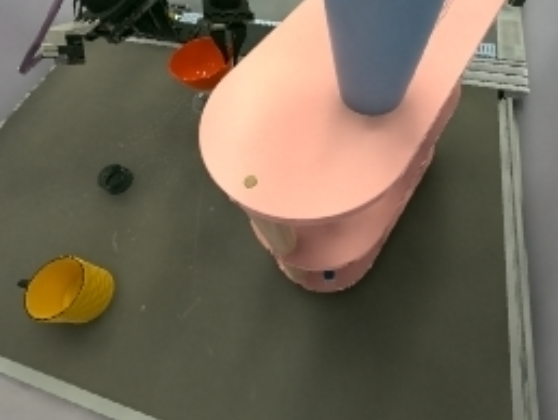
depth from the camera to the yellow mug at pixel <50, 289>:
609mm.
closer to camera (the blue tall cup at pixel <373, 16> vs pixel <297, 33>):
The blue tall cup at pixel <373, 16>.
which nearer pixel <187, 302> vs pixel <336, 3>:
Pixel <336, 3>.
